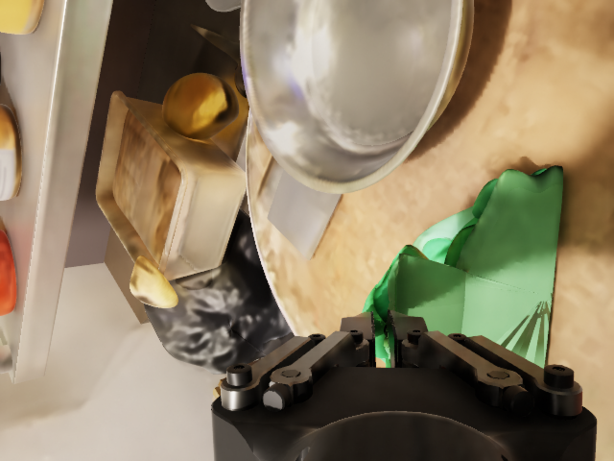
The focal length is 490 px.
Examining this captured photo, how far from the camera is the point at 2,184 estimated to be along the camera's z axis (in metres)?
0.383

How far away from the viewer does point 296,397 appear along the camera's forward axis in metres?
0.123

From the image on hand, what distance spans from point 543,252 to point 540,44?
0.120 meters

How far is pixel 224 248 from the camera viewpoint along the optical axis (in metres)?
0.623

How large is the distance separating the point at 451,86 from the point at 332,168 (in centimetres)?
9.9

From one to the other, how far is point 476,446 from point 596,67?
0.819 feet

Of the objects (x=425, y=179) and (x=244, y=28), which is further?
(x=244, y=28)

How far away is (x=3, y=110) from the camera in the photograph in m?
0.386

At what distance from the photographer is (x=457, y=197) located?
32.9 centimetres

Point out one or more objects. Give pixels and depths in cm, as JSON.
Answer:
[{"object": "shiny golden-brown ball", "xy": [183, 110], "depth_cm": 56.3}, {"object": "dark utensil", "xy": [235, 51], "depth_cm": 56.6}]

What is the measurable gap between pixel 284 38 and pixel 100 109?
477mm

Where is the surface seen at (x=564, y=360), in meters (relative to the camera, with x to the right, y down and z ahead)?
(0.152, 0.077, 0.288)

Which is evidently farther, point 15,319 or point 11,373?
point 11,373

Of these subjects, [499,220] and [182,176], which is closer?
[499,220]

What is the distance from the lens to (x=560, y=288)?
0.286 meters

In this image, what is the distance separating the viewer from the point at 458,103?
0.323m

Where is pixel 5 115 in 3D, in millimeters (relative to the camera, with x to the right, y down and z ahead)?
(-237, -90, 384)

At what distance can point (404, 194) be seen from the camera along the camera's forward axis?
359 mm
